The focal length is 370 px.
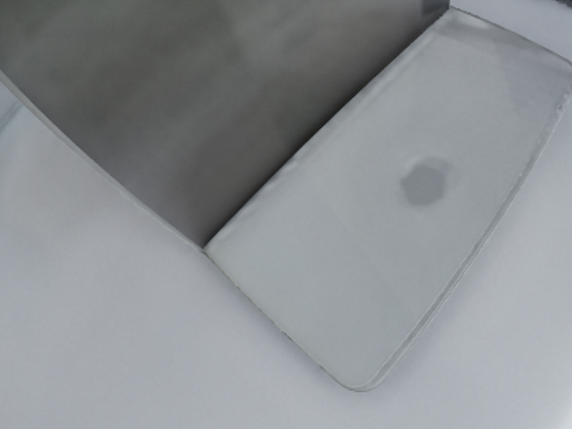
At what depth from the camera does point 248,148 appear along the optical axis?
0.153 m

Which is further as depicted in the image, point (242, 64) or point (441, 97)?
point (441, 97)

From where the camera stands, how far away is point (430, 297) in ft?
0.423

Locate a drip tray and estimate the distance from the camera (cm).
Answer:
[487,101], 15.5 cm

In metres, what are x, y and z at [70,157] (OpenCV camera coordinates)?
(-0.180, -0.043, 0.271)

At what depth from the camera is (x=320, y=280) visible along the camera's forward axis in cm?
14.6

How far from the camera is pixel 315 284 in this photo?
0.146 metres

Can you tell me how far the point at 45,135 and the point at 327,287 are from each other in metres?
0.310

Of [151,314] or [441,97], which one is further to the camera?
[151,314]

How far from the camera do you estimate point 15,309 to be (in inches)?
8.82

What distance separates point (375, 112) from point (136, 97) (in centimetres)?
11.4

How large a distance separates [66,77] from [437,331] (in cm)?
16.3

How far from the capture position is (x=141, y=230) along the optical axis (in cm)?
21.6

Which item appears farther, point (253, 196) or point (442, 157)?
point (253, 196)

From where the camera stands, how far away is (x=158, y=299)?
0.192 meters

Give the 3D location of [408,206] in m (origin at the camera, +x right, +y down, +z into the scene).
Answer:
(0.050, -0.003, 0.147)

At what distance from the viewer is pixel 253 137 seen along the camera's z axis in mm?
151

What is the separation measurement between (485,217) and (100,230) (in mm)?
223
